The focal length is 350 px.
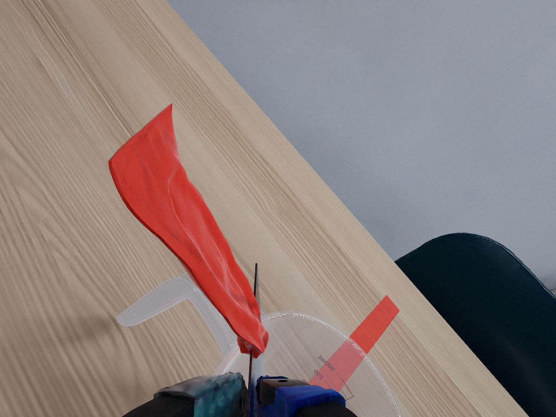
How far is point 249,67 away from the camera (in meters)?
0.77

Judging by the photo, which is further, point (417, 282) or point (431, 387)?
point (417, 282)

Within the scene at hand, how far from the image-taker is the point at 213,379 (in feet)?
0.23

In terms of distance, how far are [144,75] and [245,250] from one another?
0.758 ft

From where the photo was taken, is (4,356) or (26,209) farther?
(26,209)

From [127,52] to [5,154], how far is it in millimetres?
213

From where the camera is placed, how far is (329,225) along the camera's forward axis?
1.301 ft

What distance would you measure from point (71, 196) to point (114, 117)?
0.342 ft

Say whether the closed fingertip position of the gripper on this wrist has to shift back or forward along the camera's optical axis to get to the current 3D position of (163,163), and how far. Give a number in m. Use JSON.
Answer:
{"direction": "back", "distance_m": 0.046}

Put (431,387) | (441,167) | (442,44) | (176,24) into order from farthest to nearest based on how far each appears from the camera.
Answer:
(441,167) → (442,44) → (176,24) → (431,387)

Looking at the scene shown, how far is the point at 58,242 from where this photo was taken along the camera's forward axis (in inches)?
8.38

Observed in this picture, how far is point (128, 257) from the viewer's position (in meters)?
0.23

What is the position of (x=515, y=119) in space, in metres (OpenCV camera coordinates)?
(0.654, -0.245, 0.979)

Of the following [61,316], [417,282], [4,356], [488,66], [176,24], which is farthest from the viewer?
[488,66]

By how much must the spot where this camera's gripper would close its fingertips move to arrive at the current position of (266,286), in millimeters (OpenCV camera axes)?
(-3, 15, 191)

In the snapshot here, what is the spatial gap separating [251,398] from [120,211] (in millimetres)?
211

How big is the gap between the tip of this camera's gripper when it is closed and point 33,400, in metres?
0.13

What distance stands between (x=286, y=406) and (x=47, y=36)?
400mm

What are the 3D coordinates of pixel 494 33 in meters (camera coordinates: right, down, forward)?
(0.483, -0.390, 0.792)

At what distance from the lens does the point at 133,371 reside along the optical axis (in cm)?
19.0

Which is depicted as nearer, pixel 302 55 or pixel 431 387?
pixel 431 387

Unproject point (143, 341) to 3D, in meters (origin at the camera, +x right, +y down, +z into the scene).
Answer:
(-0.077, 0.076, 0.203)

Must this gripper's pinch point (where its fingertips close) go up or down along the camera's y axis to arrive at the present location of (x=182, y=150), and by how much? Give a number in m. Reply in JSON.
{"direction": "up", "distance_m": 0.103}

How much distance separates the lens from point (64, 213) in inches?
8.95

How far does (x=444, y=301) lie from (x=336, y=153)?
596mm

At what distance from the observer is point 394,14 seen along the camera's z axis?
2.405 feet

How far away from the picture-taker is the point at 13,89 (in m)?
0.27
